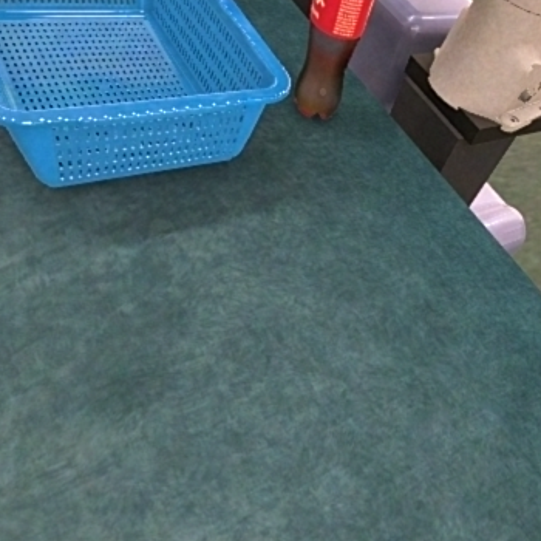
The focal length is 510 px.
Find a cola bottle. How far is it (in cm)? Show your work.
Pixel: (330, 33)
Endpoints: (312, 6), (366, 20)
Size in the image = sqrt((366 - 312)^2 + (20 - 6)^2) = 56 px
Real size ≈ 6.0 cm
Distance = focal length * real size / size in the image = 510 * 6.0 / 56 = 54.6 cm
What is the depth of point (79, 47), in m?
0.590
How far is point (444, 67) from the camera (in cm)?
71.9
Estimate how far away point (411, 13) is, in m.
0.836
